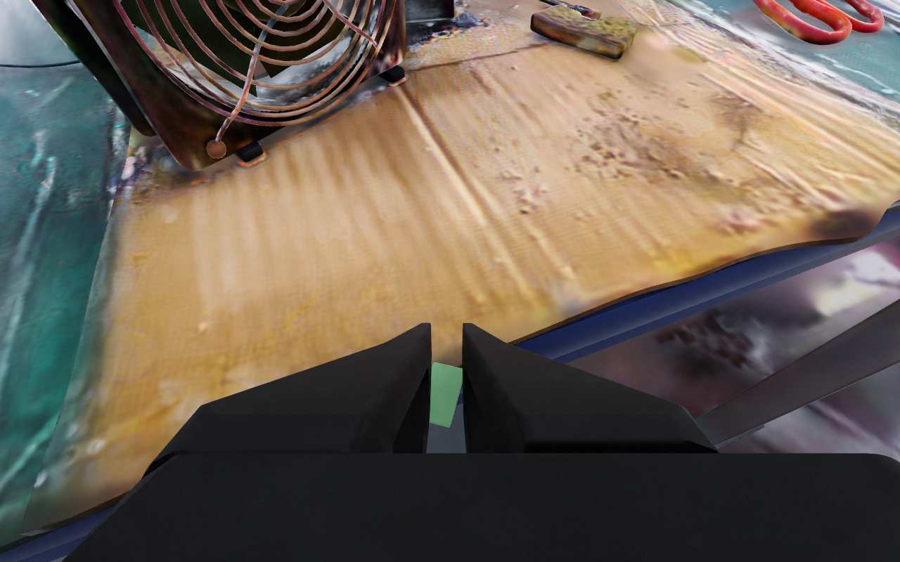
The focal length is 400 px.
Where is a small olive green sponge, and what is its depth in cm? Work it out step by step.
Position in the image: (621, 34)
Edges: (533, 13), (632, 44)
Apparent span = √((632 − 533)² + (44 − 13)²) = 104 px
True span ≈ 6.3 cm
Depth = focal length × true span ÷ apparent span = 400 × 6.3 ÷ 104 = 24.2 cm
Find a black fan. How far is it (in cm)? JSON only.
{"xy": [152, 94], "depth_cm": 14.1}
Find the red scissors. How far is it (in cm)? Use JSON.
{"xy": [796, 30], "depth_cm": 25.2}
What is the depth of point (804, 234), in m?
0.15
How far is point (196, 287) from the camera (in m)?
0.14
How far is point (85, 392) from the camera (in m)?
0.12
